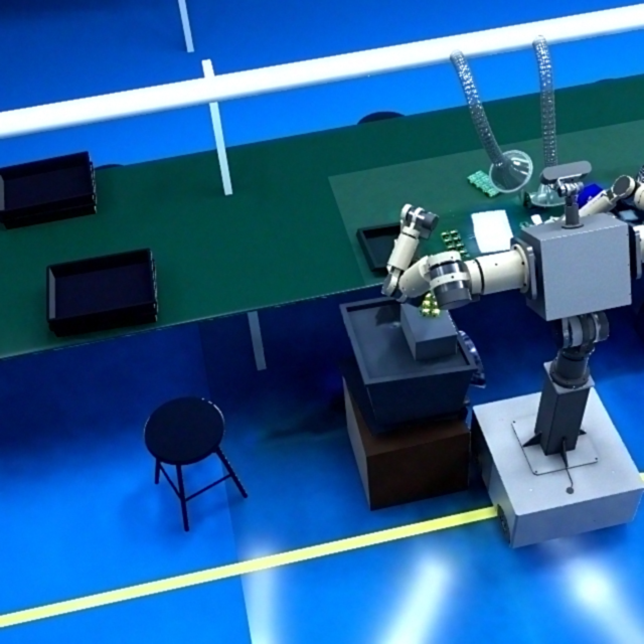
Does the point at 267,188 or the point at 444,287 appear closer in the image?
the point at 444,287

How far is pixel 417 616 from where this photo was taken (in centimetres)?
344.1

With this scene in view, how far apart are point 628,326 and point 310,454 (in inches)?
62.78

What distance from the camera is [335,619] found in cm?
345.1

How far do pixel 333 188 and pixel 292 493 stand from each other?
1285 mm

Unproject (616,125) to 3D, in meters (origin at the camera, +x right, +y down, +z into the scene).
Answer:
(1.305, -0.872, 4.169)

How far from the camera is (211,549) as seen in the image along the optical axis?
3671 millimetres

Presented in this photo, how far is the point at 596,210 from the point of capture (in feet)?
10.82

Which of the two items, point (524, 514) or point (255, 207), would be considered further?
point (255, 207)

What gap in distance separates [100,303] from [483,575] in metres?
1.77

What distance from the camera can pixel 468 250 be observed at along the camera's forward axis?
3.69m

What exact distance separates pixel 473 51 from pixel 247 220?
1.12 meters

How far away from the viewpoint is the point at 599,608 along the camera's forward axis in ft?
11.23

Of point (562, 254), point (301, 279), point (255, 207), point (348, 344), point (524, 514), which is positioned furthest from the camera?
point (348, 344)

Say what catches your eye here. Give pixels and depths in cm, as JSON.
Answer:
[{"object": "white paper sheet", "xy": [499, 231], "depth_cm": 374.6}, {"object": "brown carton", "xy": [386, 478], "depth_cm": 364.4}, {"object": "green circuit board", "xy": [450, 245], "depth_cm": 369.0}, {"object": "dark grey tub", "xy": [423, 366], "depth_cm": 341.7}, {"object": "clear fume hood", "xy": [500, 174], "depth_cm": 365.3}]

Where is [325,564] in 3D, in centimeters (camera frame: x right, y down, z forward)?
(1.3, 92.7, 360.3)

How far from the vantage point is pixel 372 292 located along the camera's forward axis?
4.56 meters

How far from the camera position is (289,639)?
341.0 cm
